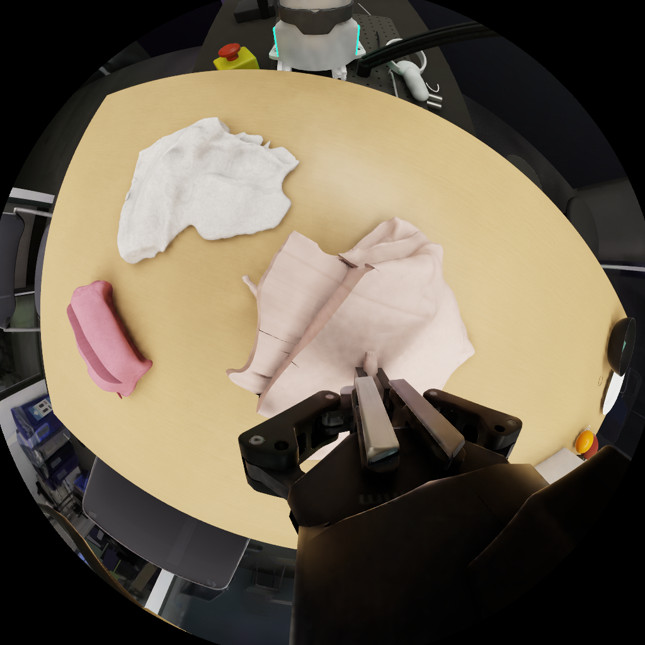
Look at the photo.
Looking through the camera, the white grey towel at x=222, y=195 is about 23.4 cm away.
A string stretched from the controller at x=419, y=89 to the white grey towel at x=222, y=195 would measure 40.4 cm.
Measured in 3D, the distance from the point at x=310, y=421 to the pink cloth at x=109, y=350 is 30.4 cm.
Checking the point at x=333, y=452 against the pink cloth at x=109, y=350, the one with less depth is the point at x=333, y=452.
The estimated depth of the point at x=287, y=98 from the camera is 22.2 cm.
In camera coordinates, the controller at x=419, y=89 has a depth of 24.4 cm.
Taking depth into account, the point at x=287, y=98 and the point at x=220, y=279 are 28.3 cm apart.
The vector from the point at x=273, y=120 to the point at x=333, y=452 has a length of 36.6 cm.
